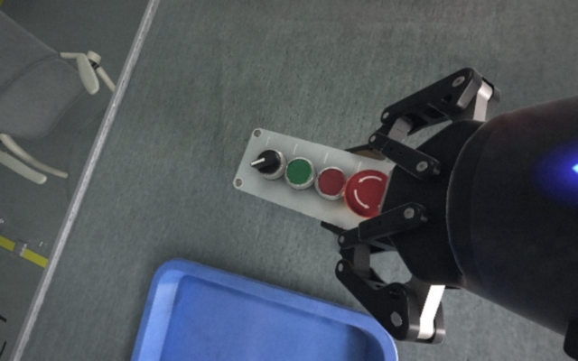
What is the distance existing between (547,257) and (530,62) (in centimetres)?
35.8

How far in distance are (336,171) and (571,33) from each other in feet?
1.196

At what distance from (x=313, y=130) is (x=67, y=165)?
1109mm

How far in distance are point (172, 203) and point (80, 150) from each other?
2.798ft

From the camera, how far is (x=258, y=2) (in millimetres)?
354

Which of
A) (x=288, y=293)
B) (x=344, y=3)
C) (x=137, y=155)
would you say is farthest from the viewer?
(x=137, y=155)

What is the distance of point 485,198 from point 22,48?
1053 millimetres

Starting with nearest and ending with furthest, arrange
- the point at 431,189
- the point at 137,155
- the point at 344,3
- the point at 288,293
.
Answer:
the point at 431,189 < the point at 288,293 < the point at 344,3 < the point at 137,155

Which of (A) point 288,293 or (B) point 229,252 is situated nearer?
(A) point 288,293

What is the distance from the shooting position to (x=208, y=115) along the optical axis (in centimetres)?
33.5

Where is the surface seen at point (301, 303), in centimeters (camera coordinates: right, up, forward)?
(1.4, -14.4, 22.5)

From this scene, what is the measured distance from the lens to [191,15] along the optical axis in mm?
384

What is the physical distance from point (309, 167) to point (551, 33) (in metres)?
0.368

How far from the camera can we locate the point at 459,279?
7.5 centimetres

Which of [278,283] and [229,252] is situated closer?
[278,283]

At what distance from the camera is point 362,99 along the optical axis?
0.282 meters

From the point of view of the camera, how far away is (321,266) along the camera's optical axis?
25.5 centimetres

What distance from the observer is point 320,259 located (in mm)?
257

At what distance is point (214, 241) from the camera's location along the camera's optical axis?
29.3cm

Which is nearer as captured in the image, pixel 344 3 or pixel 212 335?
pixel 212 335

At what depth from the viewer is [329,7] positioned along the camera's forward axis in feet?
1.052

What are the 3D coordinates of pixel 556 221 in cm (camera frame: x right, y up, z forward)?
(6.1, -0.9, 4.4)

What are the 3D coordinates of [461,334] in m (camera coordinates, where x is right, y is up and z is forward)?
(0.191, -0.170, 0.213)
